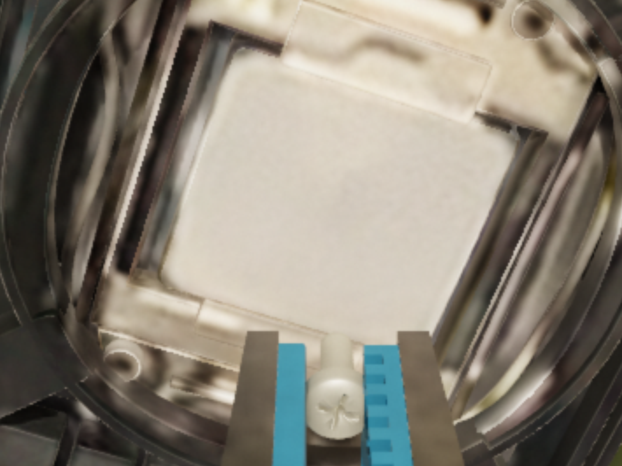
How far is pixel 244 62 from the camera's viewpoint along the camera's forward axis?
0.521 feet

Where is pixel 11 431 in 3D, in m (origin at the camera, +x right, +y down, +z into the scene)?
(-0.045, 0.030, 0.185)

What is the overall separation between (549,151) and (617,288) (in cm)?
2.2

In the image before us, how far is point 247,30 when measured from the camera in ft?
0.52

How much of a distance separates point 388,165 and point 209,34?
0.03 metres

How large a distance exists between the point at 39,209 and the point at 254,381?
0.05 meters

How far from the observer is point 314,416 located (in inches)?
5.36

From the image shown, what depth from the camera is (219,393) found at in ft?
0.60

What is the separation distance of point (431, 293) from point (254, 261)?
1.00 inches

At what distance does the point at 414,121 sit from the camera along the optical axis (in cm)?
16.2

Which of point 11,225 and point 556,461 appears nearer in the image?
point 11,225

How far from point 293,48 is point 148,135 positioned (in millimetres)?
23

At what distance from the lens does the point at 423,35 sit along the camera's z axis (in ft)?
0.52

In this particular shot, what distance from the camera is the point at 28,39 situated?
16.4 centimetres

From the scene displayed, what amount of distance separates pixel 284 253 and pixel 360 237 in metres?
0.01

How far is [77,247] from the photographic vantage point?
0.18 meters

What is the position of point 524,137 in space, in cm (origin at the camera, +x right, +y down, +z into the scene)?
(3.0, -1.3, 17.1)

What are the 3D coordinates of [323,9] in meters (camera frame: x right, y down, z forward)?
(0.002, -0.028, 0.155)

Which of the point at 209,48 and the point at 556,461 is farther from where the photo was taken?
the point at 556,461

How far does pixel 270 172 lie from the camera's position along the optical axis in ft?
0.54

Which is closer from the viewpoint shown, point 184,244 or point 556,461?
point 184,244
